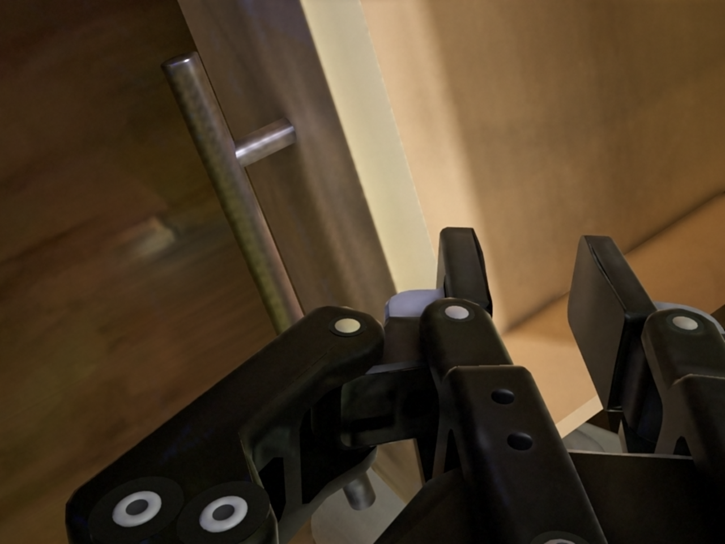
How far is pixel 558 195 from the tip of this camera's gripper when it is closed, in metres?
0.245

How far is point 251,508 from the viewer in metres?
0.086

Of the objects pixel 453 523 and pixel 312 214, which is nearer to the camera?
pixel 453 523

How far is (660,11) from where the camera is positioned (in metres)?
0.401

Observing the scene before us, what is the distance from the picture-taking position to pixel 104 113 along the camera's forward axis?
37.07 inches

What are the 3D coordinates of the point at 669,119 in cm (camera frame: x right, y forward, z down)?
(17.2, 43.0, -8.6)

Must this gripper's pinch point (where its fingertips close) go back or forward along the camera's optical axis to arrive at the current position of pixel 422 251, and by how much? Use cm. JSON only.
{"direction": "forward", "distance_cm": 7.4}

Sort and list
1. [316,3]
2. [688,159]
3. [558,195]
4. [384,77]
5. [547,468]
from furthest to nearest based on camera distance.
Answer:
[688,159] > [558,195] > [384,77] > [316,3] > [547,468]

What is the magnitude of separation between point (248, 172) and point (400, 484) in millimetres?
167

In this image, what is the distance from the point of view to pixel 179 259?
1047 mm

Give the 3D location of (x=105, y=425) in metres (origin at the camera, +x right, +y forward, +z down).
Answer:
(-0.358, 1.070, 0.214)

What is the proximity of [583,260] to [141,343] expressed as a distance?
3.168ft

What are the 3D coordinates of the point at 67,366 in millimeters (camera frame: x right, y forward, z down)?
(-392, 1017, 125)

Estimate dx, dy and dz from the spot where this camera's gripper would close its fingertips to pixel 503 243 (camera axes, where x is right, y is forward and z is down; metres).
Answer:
(0.037, 0.224, -0.014)

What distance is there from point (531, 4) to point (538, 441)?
12.21 inches

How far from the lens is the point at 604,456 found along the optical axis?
0.334 feet

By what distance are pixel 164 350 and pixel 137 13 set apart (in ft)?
1.474

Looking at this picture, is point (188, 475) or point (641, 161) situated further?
point (641, 161)

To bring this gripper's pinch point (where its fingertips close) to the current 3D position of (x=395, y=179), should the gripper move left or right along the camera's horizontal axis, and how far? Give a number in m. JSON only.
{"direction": "left", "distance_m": 0.025}

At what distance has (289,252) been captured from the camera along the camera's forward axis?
338 mm

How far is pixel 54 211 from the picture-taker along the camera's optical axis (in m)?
0.948

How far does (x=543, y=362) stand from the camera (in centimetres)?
38.7

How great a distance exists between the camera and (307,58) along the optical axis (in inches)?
8.53

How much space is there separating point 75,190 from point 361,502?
0.753m

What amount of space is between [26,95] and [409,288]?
79.0 cm

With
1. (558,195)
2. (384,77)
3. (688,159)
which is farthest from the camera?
(688,159)

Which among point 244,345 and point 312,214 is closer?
point 312,214
